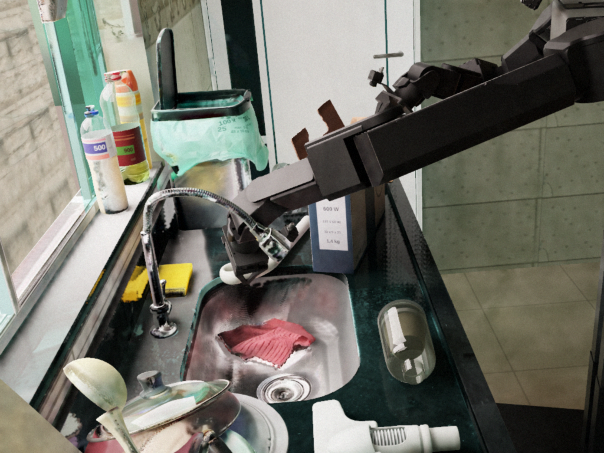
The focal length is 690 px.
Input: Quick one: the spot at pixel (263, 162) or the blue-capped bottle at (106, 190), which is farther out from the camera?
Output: The spot at pixel (263, 162)
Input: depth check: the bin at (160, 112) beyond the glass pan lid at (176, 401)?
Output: Yep
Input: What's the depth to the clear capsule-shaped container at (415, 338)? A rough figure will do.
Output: 104cm
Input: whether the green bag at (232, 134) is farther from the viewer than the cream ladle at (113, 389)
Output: Yep
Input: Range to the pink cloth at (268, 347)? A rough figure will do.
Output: 142cm
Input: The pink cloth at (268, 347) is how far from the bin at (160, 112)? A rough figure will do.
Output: 58cm
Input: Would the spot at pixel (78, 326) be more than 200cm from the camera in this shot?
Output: Nope
